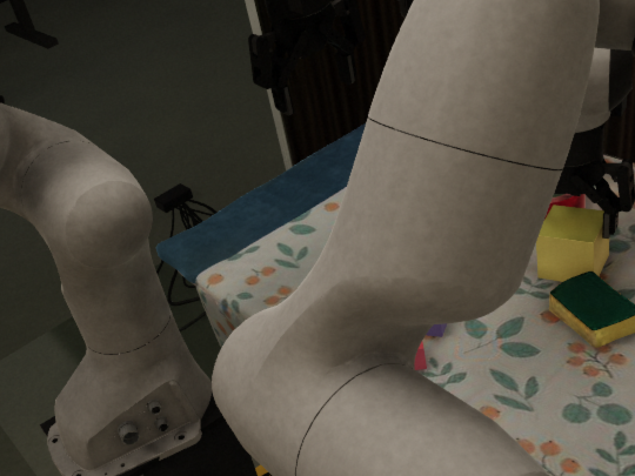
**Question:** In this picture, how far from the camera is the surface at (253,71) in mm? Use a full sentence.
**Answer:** The surface at (253,71) has a depth from the camera of 987 millimetres.

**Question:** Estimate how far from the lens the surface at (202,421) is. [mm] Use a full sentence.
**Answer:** In camera coordinates, the surface at (202,421) has a depth of 1034 millimetres.

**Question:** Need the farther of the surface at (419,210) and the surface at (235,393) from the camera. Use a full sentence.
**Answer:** In this photo, of the surface at (419,210) and the surface at (235,393), the more distant one is the surface at (235,393).

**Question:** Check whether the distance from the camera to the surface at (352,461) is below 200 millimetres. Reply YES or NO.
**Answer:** NO

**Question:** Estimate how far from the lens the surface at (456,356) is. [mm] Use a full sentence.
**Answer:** From the viewpoint of this photo, the surface at (456,356) is 1062 millimetres away.

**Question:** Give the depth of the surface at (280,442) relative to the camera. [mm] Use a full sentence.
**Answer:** From where the picture was taken, the surface at (280,442) is about 510 millimetres away.

